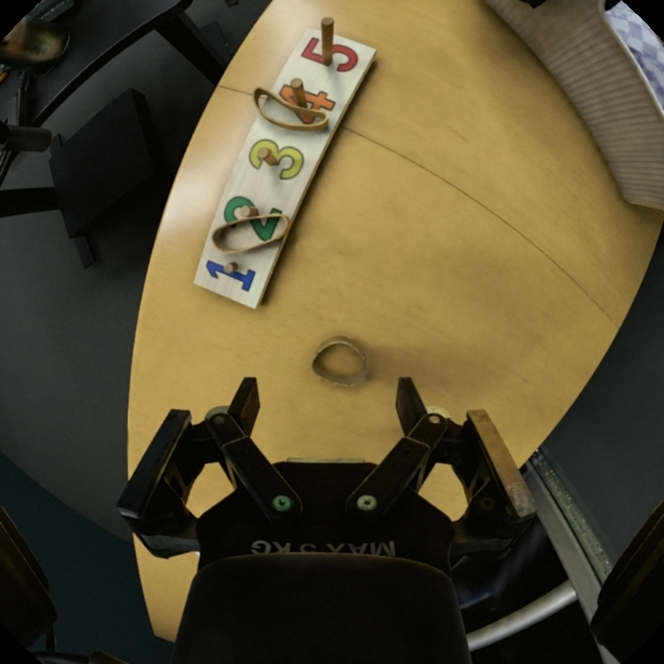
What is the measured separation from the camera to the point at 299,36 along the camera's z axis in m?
0.150

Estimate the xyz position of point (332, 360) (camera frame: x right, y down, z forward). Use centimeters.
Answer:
(0.0, 2.3, 24.9)

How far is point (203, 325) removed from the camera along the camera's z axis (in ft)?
0.782

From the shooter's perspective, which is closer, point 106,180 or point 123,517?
point 123,517

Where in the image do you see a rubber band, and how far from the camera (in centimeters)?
(219, 245), 19.3 centimeters

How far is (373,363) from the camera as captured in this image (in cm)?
25.0

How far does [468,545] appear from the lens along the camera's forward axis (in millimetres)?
76

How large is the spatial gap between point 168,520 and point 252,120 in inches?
9.39

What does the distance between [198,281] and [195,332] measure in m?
0.051

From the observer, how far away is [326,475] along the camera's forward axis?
100mm

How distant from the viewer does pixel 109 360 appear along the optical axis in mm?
1102

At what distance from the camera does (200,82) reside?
0.708 meters

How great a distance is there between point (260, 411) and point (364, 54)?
1.007ft

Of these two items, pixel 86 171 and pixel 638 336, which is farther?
pixel 86 171

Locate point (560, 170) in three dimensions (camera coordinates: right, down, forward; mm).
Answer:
(196, -139, 182)

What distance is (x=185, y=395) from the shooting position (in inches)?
10.45

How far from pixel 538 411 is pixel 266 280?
12.12 inches

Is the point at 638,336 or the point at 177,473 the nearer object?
the point at 177,473
